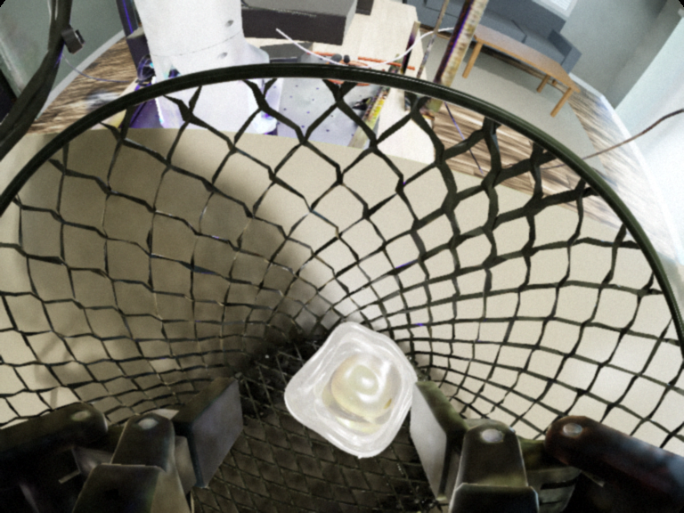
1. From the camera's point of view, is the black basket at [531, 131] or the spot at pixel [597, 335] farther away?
spot at pixel [597, 335]
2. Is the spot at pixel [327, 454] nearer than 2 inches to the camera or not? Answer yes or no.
No.
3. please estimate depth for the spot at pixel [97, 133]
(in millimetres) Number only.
171
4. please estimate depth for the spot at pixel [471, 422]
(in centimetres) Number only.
6.2
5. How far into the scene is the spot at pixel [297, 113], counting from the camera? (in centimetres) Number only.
44.1
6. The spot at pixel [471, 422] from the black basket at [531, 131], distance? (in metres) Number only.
0.068
